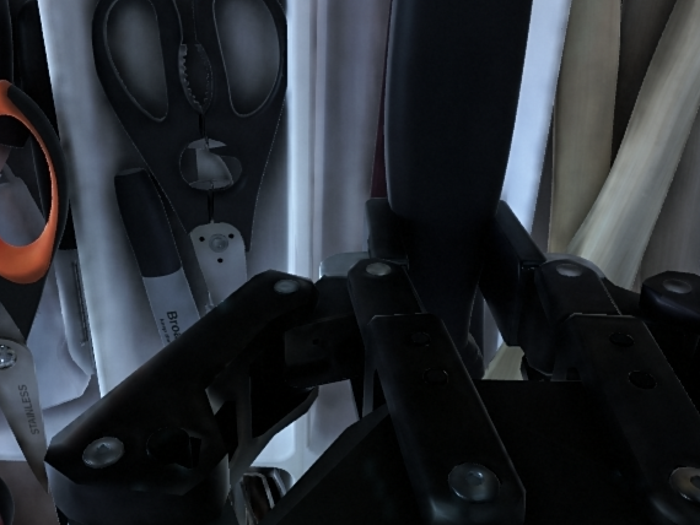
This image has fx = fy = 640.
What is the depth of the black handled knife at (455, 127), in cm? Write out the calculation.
True span ≈ 2.9 cm
Edge pixels: (384, 119), (513, 135)
Apparent span = √((513 - 384)² + (135 - 119)²) = 130 px
Depth = focal length · true span / apparent span = 640 · 2.9 / 130 = 14.3 cm
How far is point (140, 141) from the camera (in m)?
0.282
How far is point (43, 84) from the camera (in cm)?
26.5
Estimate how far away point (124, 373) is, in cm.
32.5
